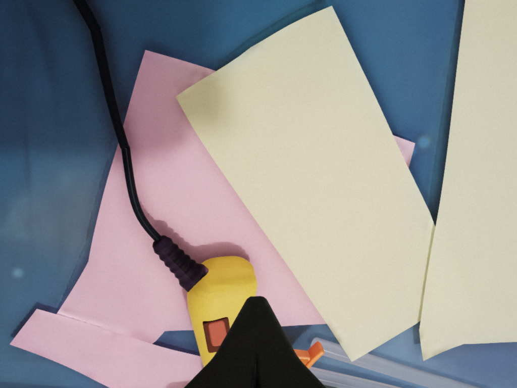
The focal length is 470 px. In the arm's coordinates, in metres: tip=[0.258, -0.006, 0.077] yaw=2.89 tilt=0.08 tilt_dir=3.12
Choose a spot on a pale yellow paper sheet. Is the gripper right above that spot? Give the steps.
Pale yellow paper sheet: pixel (314, 124)
Where the gripper would land: (244, 192)
Error right in the picture ~ 0.026 m
Error up in the picture ~ 0.027 m
Picture right, in the arm's axes = (cos(yaw), sin(yaw)) = (cos(2.89), sin(2.89)) = (-0.969, 0.249)
Picture up, in the arm's axes = (-sin(yaw), cos(yaw)) = (-0.249, -0.969)
Move = error right * picture right + error up * picture up = 0.026 * (-0.969, 0.249) + 0.027 * (-0.249, -0.969) = (-0.032, -0.020) m
Goal = tip + move = (0.258, -0.006) + (-0.032, -0.020) = (0.226, -0.026) m
Distance to move = sqrt((-0.032)**2 + (-0.020)**2) = 0.038 m
Lined up (within 0.02 m)? 0.038 >= 0.02, so no
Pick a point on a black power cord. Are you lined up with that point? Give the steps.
Black power cord: pixel (101, 53)
Where the gripper would land: (244, 192)
Error right in the picture ~ -0.048 m
Error up in the picture ~ 0.053 m
Picture right, in the arm's axes = (cos(yaw), sin(yaw)) = (cos(2.89), sin(2.89)) = (-0.969, 0.249)
Picture up, in the arm's axes = (-sin(yaw), cos(yaw)) = (-0.249, -0.969)
Move = error right * picture right + error up * picture up = -0.048 * (-0.969, 0.249) + 0.053 * (-0.249, -0.969) = (0.033, -0.063) m
Goal = tip + move = (0.258, -0.006) + (0.033, -0.063) = (0.291, -0.069) m
Distance to move = sqrt(0.033**2 + (-0.063)**2) = 0.071 m
Lined up (within 0.02 m)? 0.071 >= 0.02, so no
